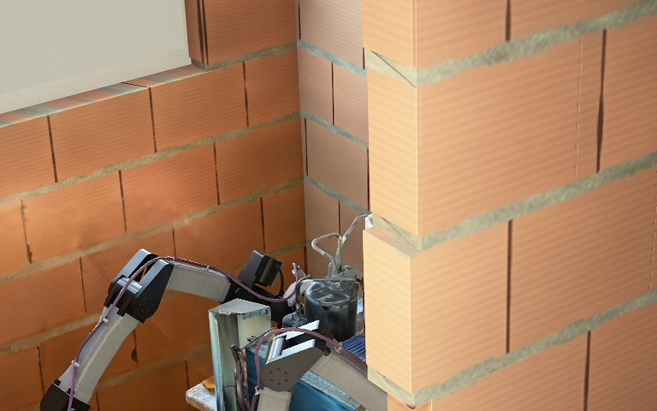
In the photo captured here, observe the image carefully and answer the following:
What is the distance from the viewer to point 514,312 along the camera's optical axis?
1.845 m

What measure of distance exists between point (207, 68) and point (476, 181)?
2357 mm

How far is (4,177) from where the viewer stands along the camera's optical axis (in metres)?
3.744

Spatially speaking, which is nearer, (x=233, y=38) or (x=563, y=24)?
(x=563, y=24)

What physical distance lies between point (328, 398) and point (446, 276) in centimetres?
103.4

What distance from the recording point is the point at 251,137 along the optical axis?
416.6cm

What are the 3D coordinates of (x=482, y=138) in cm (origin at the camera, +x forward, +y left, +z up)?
(170.9, -17.9, 7.8)

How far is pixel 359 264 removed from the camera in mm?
4203

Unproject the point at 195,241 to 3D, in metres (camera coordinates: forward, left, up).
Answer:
(4.166, 0.375, -0.100)

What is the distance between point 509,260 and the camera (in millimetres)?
1807

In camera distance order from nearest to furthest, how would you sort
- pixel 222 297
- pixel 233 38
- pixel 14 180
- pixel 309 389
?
pixel 309 389 → pixel 222 297 → pixel 14 180 → pixel 233 38

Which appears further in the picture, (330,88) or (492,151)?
(330,88)

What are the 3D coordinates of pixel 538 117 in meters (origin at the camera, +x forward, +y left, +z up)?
(1.754, -0.249, 0.104)

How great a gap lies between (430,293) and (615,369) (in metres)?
0.398

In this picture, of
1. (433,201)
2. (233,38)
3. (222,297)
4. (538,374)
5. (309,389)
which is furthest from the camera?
(233,38)

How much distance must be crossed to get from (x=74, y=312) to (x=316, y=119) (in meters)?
0.860

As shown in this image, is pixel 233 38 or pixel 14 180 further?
pixel 233 38

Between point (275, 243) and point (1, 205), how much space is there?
2.943 ft

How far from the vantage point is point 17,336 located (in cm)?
391.9

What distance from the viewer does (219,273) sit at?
311.2 centimetres

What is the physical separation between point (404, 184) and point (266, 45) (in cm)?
245.2

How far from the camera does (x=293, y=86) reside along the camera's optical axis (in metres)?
4.196

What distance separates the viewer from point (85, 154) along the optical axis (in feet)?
12.675
